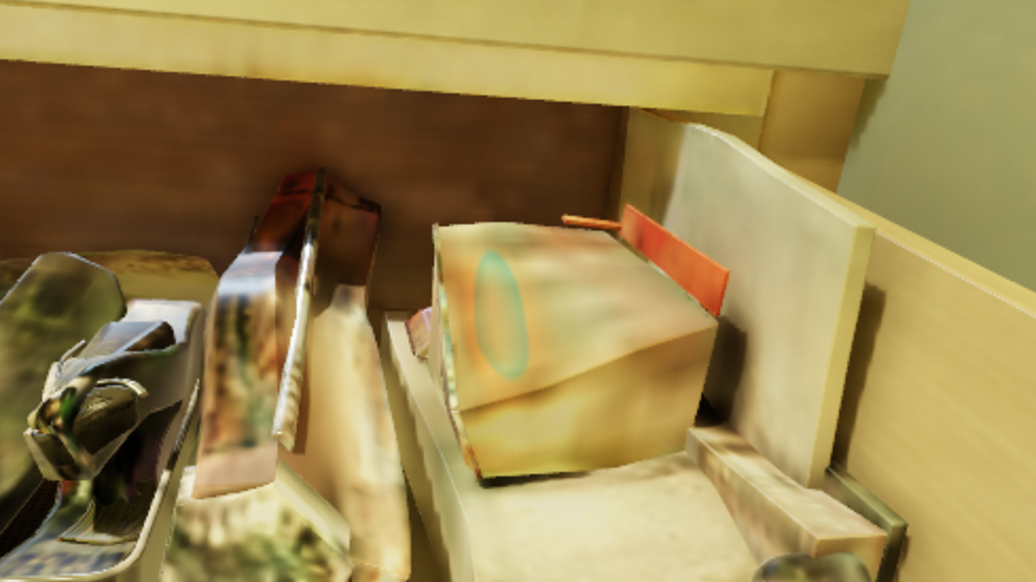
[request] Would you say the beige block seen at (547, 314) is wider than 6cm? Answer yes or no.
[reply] yes
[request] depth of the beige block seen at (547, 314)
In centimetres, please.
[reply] Estimated at 30.1cm.
